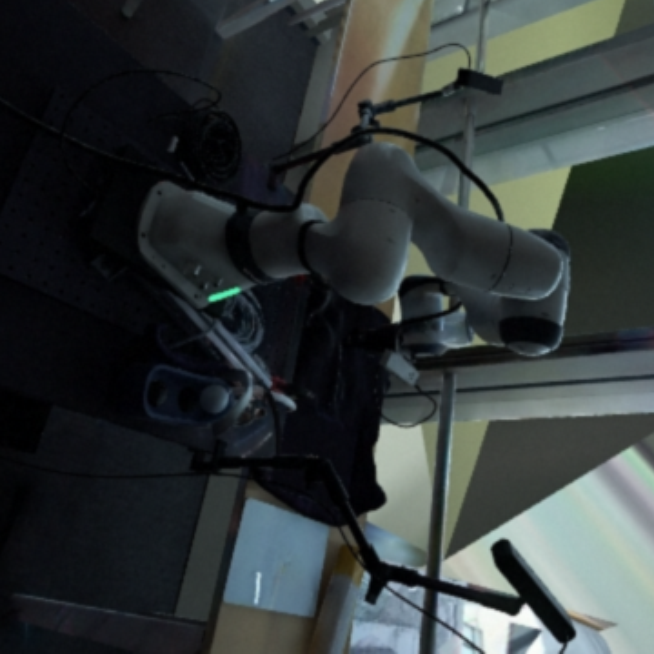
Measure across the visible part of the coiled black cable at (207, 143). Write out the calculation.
Physical span ≈ 13.4 cm
Opposite edges: (180, 133), (243, 157)
Span in the image = √((243 - 180)² + (157 - 133)²) = 67 px
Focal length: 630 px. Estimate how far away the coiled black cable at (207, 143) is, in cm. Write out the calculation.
Depth = focal length × physical span / span in the image = 630 × 13.4 / 67 = 126.0 cm
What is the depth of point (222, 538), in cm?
211.9
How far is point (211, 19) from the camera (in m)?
2.464
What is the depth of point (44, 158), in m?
0.916
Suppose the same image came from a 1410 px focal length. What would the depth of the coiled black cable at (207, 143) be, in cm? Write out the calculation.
Depth = focal length × physical span / span in the image = 1410 × 13.4 / 67 = 282.0 cm
